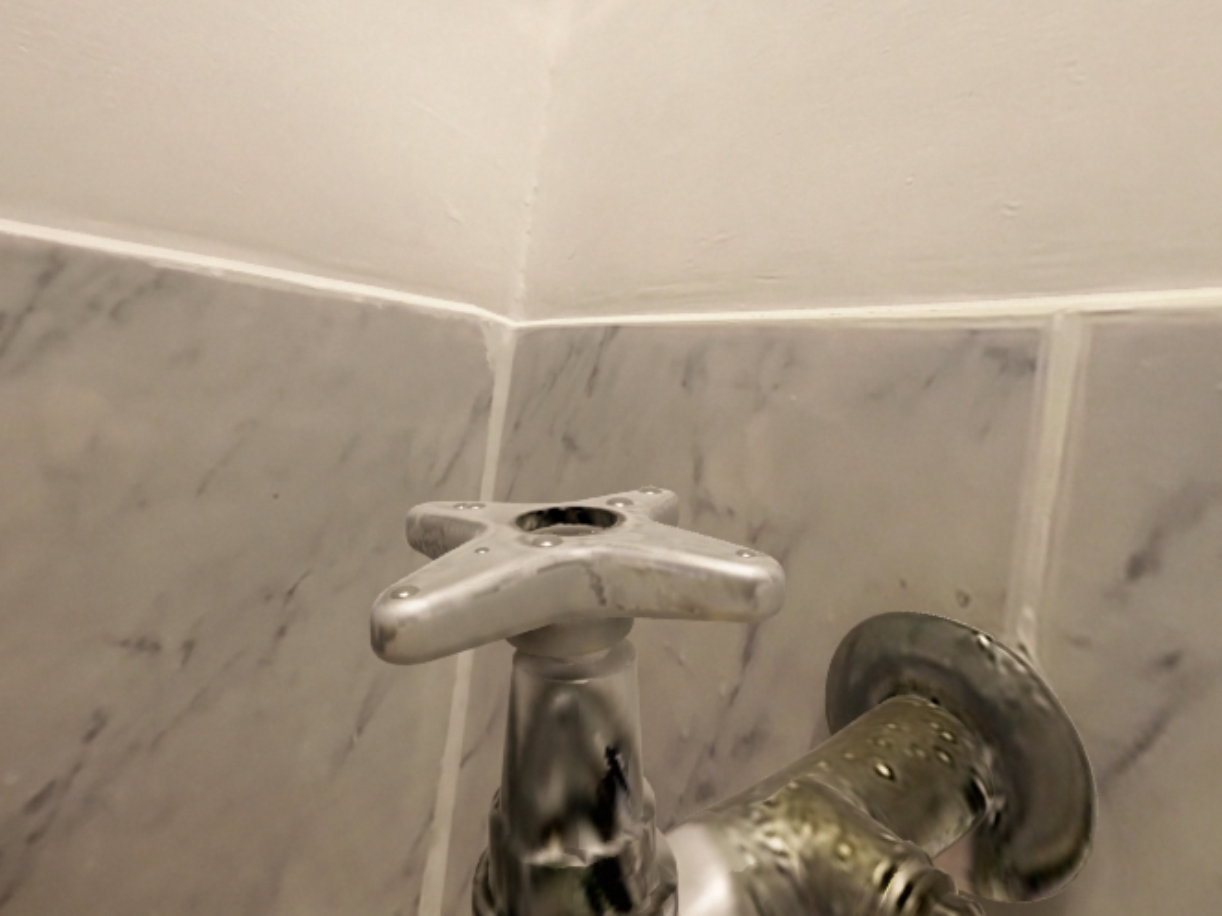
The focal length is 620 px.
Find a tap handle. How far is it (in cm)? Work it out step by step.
Pixel: (564, 559)
Edges: (389, 587), (775, 560)
Apparent span = √((775 - 389)² + (587 - 560)²) = 387 px
Physical span ≈ 3.7 cm
Depth = focal length · physical span / apparent span = 620 · 3.7 / 387 = 5.9 cm
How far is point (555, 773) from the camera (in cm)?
6.9
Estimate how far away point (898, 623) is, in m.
0.14
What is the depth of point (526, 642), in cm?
6.9
